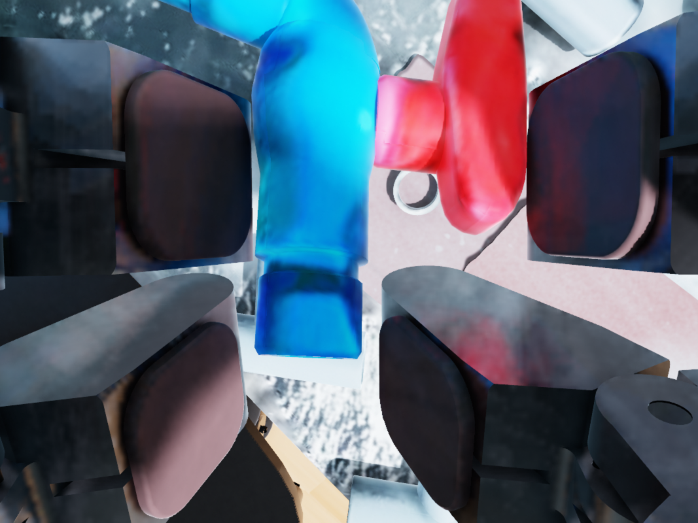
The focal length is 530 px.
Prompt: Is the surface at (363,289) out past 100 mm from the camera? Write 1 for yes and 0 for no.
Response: 1

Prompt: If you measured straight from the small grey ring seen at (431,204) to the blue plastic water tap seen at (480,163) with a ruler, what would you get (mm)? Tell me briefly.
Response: Roughly 127 mm in a straight line.

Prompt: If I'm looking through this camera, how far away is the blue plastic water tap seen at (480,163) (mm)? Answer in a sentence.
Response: I'd say 96 mm.

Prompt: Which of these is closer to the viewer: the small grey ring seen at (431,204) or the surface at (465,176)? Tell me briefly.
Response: The surface at (465,176), I think.

